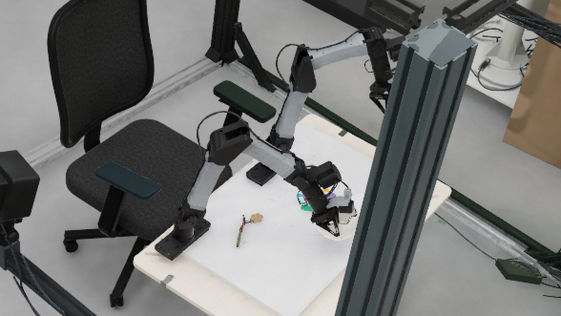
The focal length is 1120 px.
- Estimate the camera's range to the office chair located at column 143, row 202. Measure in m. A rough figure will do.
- 3.8m
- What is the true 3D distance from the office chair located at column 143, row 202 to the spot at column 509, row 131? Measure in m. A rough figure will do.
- 1.9m
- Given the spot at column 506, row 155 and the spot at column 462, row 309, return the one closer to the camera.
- The spot at column 462, row 309
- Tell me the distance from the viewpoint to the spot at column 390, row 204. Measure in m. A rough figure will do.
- 1.7m
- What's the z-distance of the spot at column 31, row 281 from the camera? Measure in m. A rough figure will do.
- 2.8m
